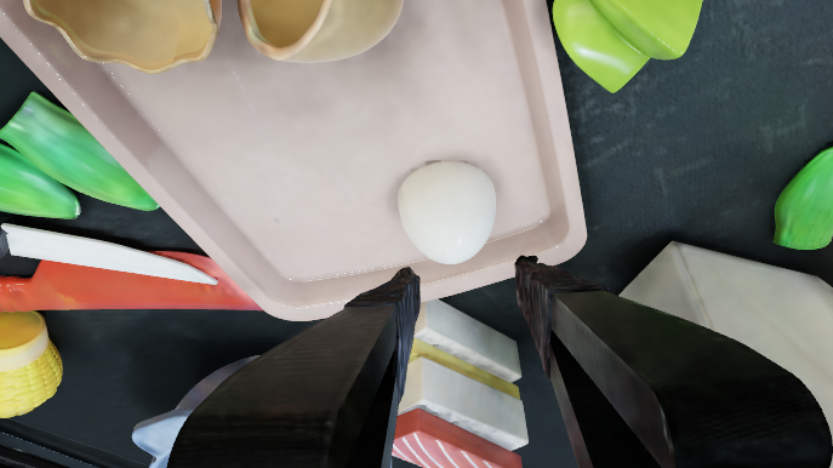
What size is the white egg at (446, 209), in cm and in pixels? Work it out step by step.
Actual size ≈ 3.8 cm
Edges: (446, 161), (446, 264)
Apparent size = 264 − 161 = 103 px
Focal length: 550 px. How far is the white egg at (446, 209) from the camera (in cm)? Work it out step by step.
Depth = focal length × actual size ÷ apparent size = 550 × 3.8 ÷ 103 = 20.3 cm
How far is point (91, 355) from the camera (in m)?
0.290
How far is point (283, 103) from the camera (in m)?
0.188
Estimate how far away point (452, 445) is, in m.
0.231
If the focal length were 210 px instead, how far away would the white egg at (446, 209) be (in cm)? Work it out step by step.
Depth = focal length × actual size ÷ apparent size = 210 × 3.8 ÷ 103 = 7.7 cm
